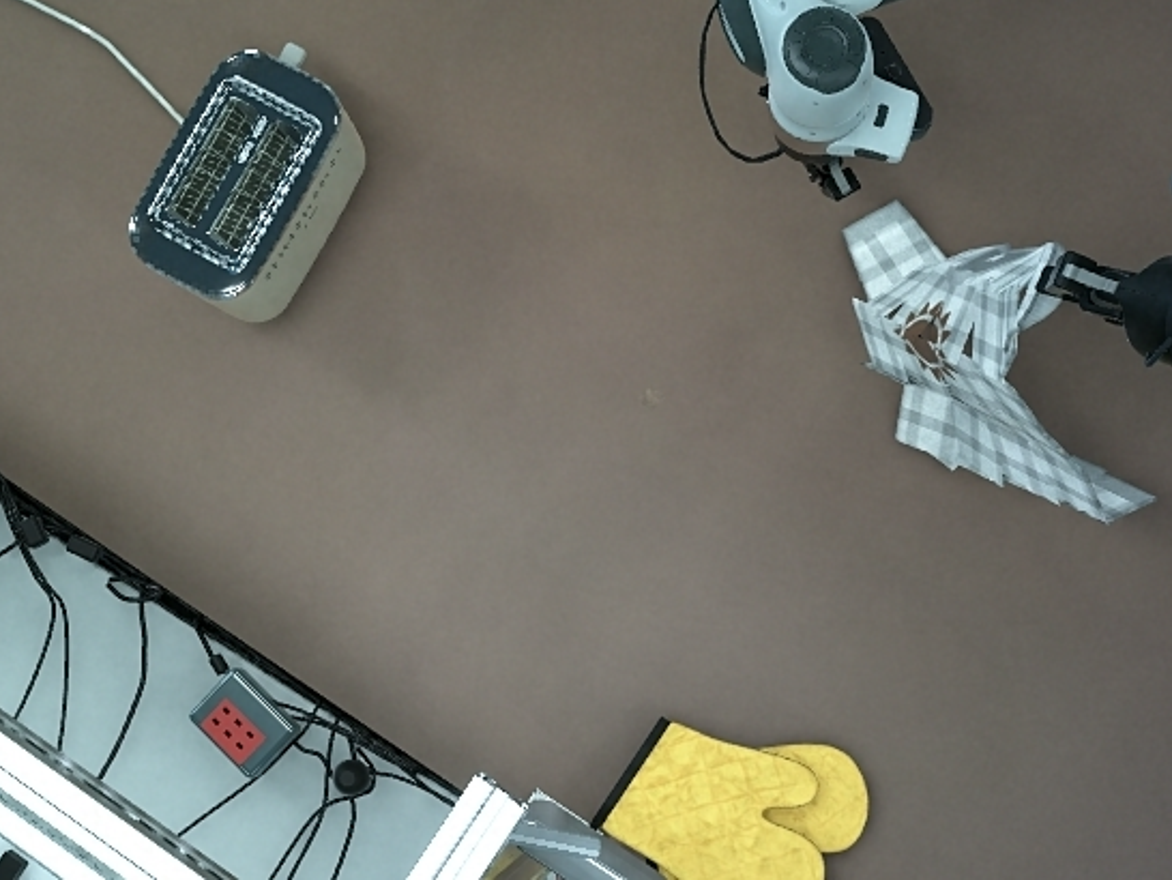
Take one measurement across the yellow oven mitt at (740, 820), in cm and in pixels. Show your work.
True size ≈ 20.7 cm
Edges: (618, 781), (817, 846)
Size in the image = √((817 − 618)² + (846 − 781)²) = 209 px
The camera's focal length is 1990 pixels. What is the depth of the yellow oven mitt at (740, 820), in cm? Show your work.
Distance = focal length × true size ÷ size in the image = 1990 × 20.7 ÷ 209 = 197.1 cm
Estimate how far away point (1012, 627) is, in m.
2.017
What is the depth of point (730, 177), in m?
2.119
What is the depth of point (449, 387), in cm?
213.7
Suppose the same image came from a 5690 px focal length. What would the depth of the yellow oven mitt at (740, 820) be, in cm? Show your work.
Distance = focal length × true size ÷ size in the image = 5690 × 20.7 ÷ 209 = 563.6 cm
